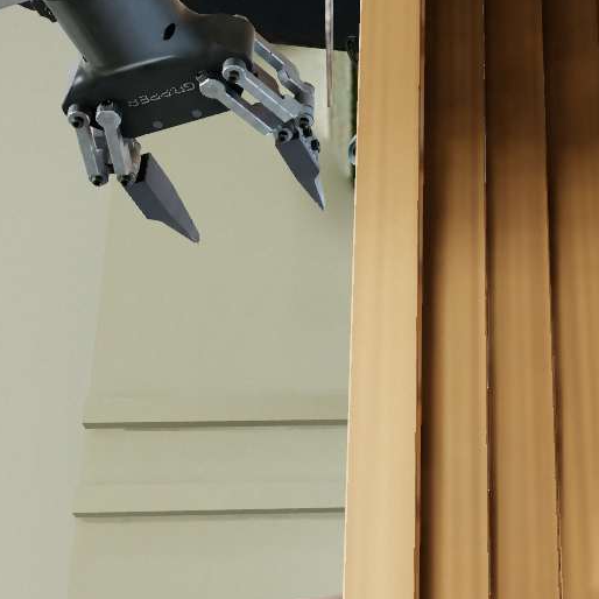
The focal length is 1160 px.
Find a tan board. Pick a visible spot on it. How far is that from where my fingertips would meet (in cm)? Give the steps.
Where the fingertips would meet: pixel (520, 589), depth ≈ 22.7 cm
Tan board: pixel (452, 515), depth ≈ 18.9 cm
Forward = object depth − fingertip depth = 18.9 − 22.7 = -3.8 cm
Right of the fingertips ≈ -1.3 cm
Down from the fingertips ≈ -2.3 cm
Total distance = √(forward² + right² + down²) = √((-3.8)² + (-1.3)² + (-2.3)²) = 4.6 cm
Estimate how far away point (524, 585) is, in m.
0.19
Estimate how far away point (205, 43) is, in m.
0.51
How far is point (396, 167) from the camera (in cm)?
20.3
